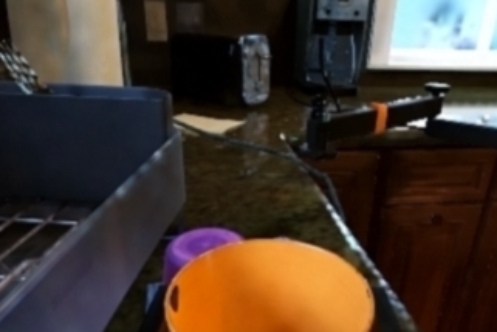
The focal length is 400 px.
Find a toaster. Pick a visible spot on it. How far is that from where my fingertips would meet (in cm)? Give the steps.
Where the fingertips would meet: pixel (270, 294), depth ≈ 16.8 cm
Toaster: pixel (223, 61), depth ≈ 100.1 cm
Forward = object depth - fingertip depth = 100.1 - 16.8 = 83.3 cm
Right of the fingertips ≈ -12.7 cm
Down from the fingertips ≈ -39.7 cm
Straight-line distance = √(forward² + right² + down²) = √(83.3² + (-12.7)² + (-39.7)²) = 93.1 cm
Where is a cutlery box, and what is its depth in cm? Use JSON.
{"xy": [36, 140], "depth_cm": 36.9}
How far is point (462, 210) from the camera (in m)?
1.063
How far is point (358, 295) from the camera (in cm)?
16.0
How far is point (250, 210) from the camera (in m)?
0.512
